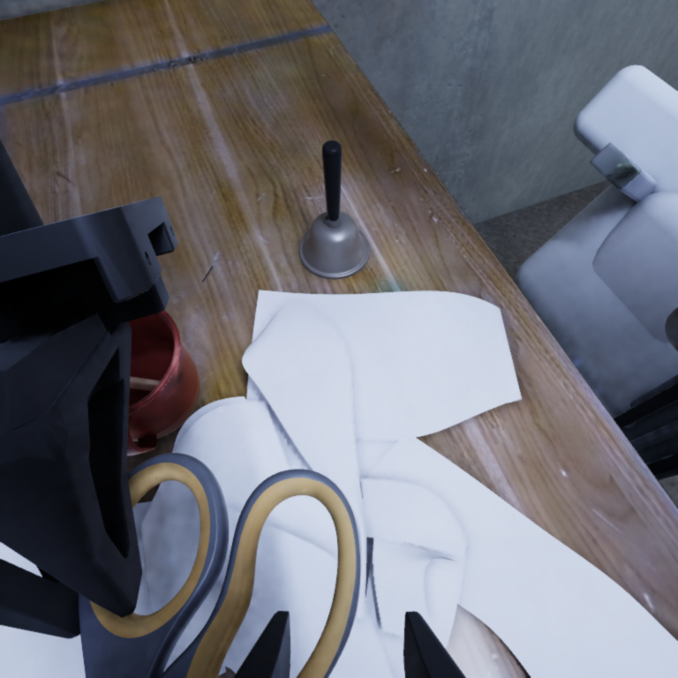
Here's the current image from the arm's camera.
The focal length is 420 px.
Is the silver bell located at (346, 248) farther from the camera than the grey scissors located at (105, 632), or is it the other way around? the silver bell
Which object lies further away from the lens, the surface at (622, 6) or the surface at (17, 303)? the surface at (622, 6)
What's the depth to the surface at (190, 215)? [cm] 46.2 cm
